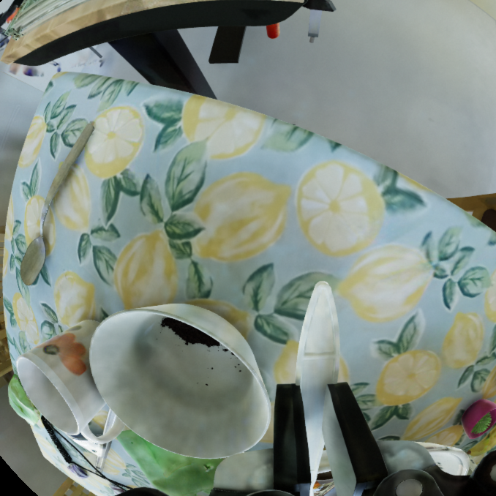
The gap between the jaw tips and the metal spoon is about 33.0 cm.
Measured sideways from the fingers, the position of the white bowl at pixel (127, 368) is 15.0 cm to the left.
Looking down the gripper's axis, the fingertips are behind the white bowl at pixel (127, 368) by 10.5 cm.
